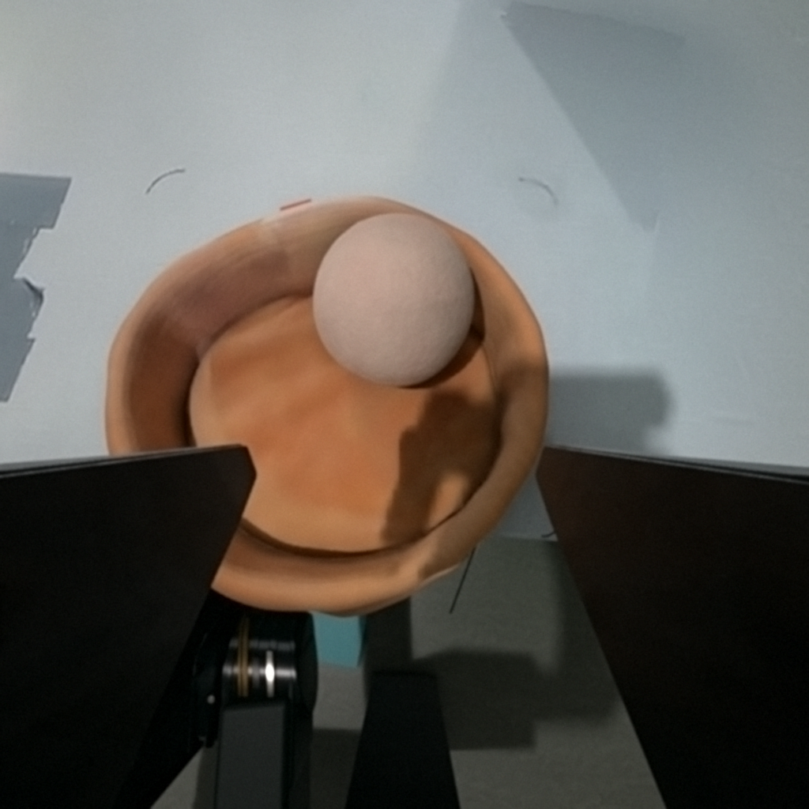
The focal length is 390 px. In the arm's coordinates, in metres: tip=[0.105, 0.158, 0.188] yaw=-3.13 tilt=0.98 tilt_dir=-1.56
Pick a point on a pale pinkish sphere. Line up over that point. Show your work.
Pale pinkish sphere: at (420, 280)
Going straight down, the gripper lands at: (401, 492)
Error right in the picture ≈ 0.009 m
Error up in the picture ≈ 0.085 m
Picture right, in the arm's axes = (cos(yaw), sin(yaw)) = (cos(-3.13), sin(-3.13)) = (-1.000, -0.012)
Picture up, in the arm's axes = (-sin(yaw), cos(yaw)) = (0.012, -1.000)
Move = error right * picture right + error up * picture up = 0.009 * (-1.000, -0.012) + 0.085 * (0.012, -1.000) = (-0.008, -0.085) m
Target = tip + move = (0.105, 0.158) + (-0.008, -0.085) = (0.097, 0.073) m
Length of the move = sqrt((-0.008)^2 + (-0.085)^2) = 0.085 m
Already lined up (within 0.02 m)? 0.085 >= 0.02, so no
